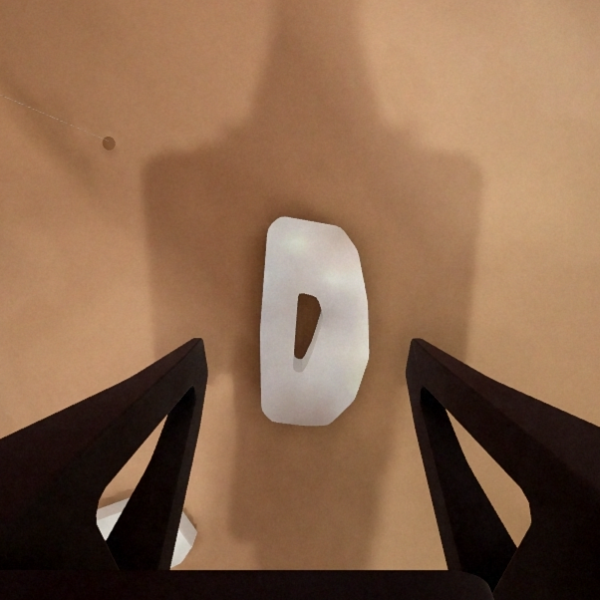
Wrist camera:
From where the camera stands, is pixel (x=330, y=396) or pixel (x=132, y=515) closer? pixel (x=132, y=515)
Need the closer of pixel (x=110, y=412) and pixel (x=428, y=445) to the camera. pixel (x=110, y=412)
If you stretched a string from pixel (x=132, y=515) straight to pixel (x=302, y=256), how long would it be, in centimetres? 8.1 cm
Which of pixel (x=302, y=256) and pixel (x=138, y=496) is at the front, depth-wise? pixel (x=138, y=496)
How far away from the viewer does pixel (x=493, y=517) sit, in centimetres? 9.0 cm
